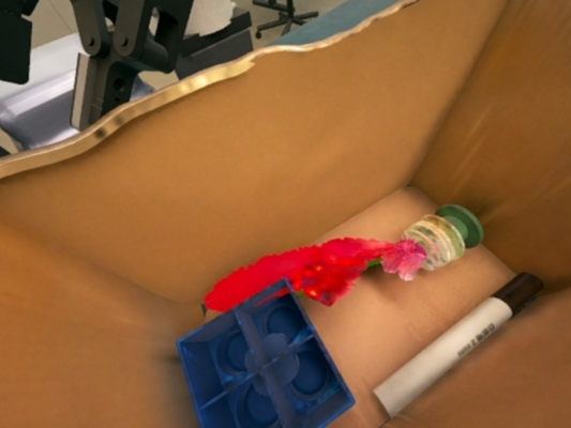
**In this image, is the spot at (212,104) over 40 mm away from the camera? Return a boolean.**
True

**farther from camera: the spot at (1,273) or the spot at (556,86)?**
The spot at (556,86)

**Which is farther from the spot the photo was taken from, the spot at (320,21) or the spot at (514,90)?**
The spot at (320,21)

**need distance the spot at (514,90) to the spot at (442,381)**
172 mm

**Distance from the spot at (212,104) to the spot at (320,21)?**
541 mm

